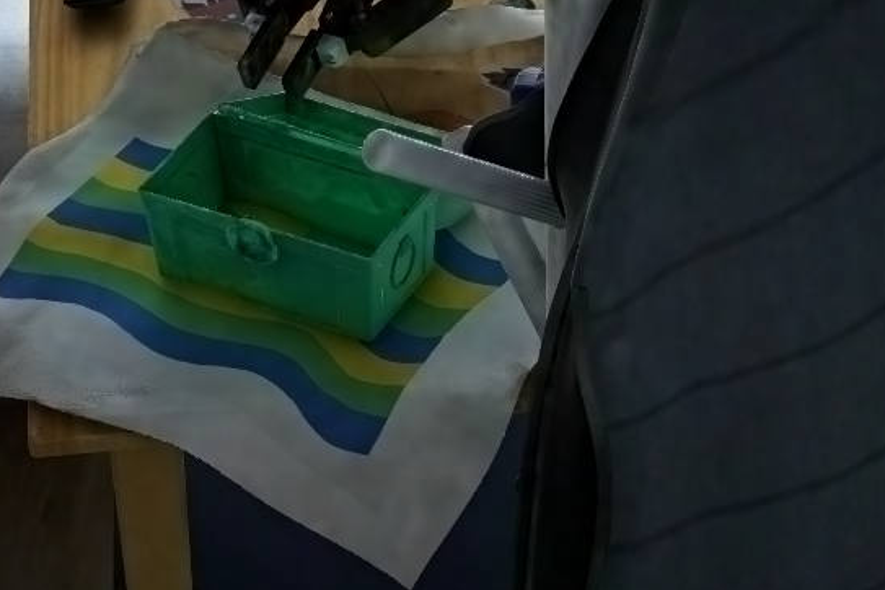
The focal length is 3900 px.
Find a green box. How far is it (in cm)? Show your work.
Pixel: (183, 207)
Edges: (161, 163), (433, 247)
Size in the image = √((433 - 161)² + (247 - 163)²) = 285 px
Physical size ≈ 15.0 cm
Distance = focal length × physical size / size in the image = 3900 × 15.0 / 285 = 205.3 cm
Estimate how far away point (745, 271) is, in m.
1.50
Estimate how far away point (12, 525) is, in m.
3.37
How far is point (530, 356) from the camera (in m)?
1.99
